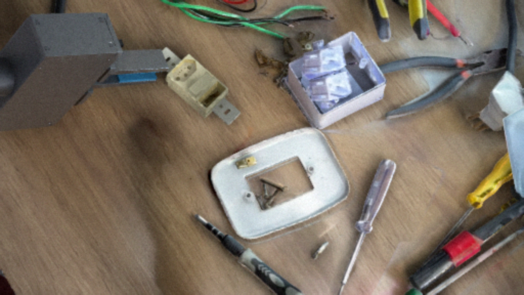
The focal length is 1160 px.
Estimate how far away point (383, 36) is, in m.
1.22
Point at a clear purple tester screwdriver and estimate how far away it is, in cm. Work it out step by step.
Position in the image: (377, 197)
Edges: (340, 283), (390, 159)
Apparent size = sqrt((390 - 340)^2 + (283 - 159)^2) = 134 px
True size: about 13.8 cm
Distance = focal length * true size / apparent size = 1160 * 13.8 / 134 = 119.5 cm
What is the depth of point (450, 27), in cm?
126.1
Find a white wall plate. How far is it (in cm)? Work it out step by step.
Position in the image: (337, 184)
Edges: (223, 207), (336, 157)
Apparent size = sqrt((336 - 223)^2 + (207 - 157)^2) = 124 px
True size: about 12.9 cm
Distance = focal length * true size / apparent size = 1160 * 12.9 / 124 = 120.7 cm
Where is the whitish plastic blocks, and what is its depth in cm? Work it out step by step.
Position in the image: (332, 60)
Edges: (303, 76), (341, 68)
Apparent size = sqrt((341 - 303)^2 + (76 - 68)^2) = 39 px
True size: about 4.1 cm
Distance = focal length * true size / apparent size = 1160 * 4.1 / 39 = 121.9 cm
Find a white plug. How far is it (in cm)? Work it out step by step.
Position in the image: (513, 93)
Edges: (479, 131), (519, 82)
Apparent size = sqrt((519 - 479)^2 + (131 - 82)^2) = 63 px
True size: about 6.6 cm
Distance = focal length * true size / apparent size = 1160 * 6.6 / 63 = 121.5 cm
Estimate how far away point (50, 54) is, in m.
1.02
